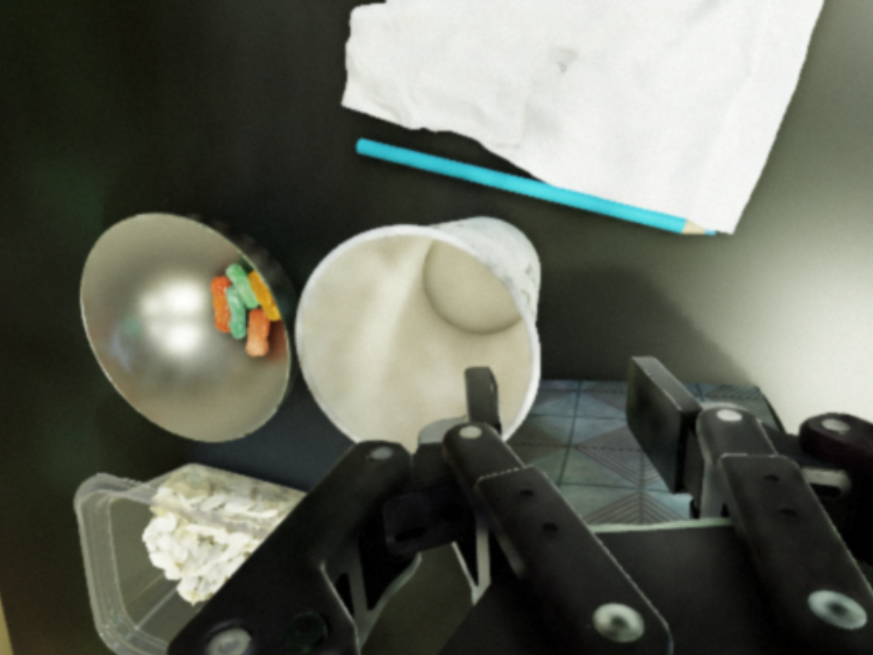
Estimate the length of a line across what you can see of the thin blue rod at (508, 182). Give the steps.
Real span ≈ 17.5 cm
Endpoints: (357, 144), (715, 234)
Span in the image = √((715 − 357)² + (234 − 144)²) = 369 px
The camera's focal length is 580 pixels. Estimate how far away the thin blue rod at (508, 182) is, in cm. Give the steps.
Depth = focal length × real span ÷ span in the image = 580 × 17.5 ÷ 369 = 27.5 cm
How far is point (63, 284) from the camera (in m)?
0.385
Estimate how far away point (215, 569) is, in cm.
39.6
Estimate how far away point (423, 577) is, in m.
0.386
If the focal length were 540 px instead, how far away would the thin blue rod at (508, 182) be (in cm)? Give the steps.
Depth = focal length × real span ÷ span in the image = 540 × 17.5 ÷ 369 = 25.6 cm
